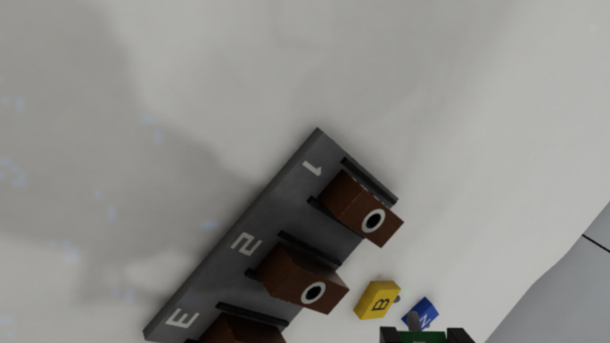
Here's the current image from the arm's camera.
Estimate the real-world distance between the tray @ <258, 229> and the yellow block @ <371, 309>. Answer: 5.0 inches
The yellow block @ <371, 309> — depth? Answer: 11.0 inches
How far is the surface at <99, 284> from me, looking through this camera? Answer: 6.7 inches
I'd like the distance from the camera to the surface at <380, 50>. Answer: 7.1 inches
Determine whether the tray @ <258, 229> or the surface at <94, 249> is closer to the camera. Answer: the surface at <94, 249>
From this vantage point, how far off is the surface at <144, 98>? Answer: 5.6 inches
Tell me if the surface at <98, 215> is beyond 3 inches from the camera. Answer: yep
